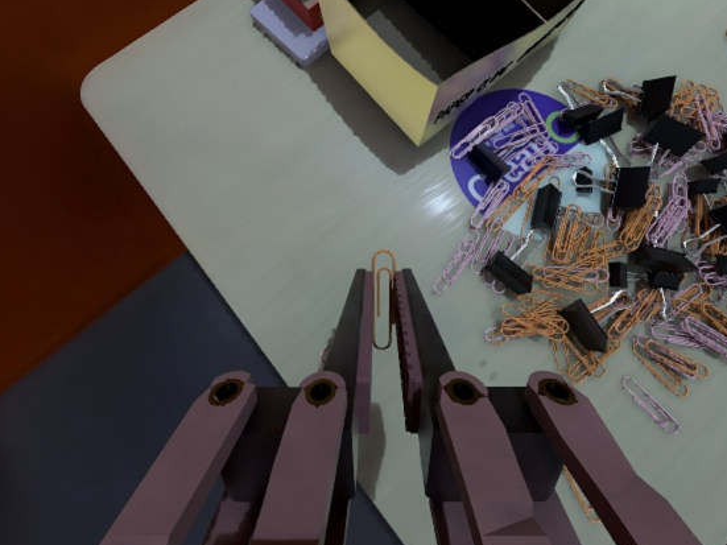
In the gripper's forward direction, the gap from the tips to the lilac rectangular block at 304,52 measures 7 in.
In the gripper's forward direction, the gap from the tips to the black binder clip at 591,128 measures 5 in.
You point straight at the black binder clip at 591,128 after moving 7 in right and 3 in up.
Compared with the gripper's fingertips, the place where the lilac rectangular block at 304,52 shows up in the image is higher.
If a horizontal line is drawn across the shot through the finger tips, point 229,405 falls below it.
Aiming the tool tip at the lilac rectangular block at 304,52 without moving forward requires 3 in left and 5 in up.
